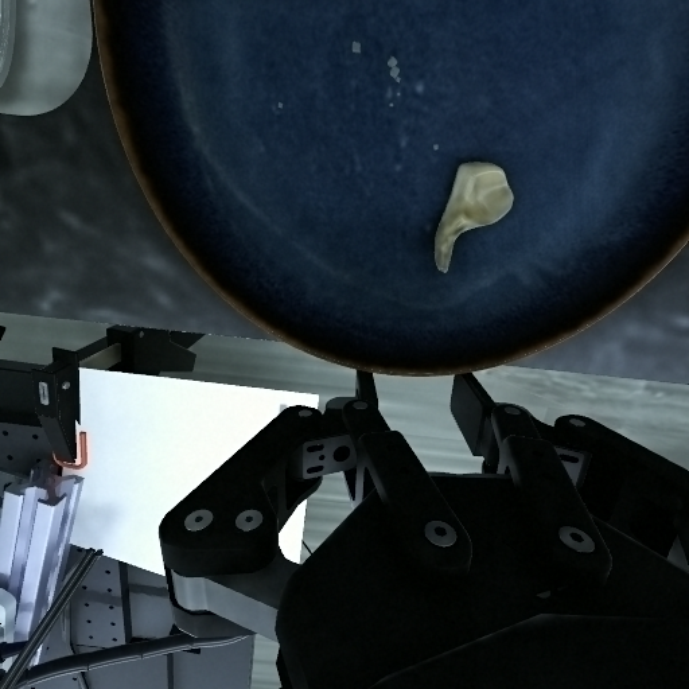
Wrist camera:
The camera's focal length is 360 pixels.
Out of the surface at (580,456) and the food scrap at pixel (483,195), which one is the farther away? food scrap at pixel (483,195)
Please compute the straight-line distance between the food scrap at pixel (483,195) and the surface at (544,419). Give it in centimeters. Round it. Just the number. 120
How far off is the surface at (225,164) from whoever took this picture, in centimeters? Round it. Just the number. 14
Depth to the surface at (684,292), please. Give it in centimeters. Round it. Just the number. 16
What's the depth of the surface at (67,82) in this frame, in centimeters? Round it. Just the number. 26
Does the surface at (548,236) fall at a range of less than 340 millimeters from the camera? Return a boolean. true
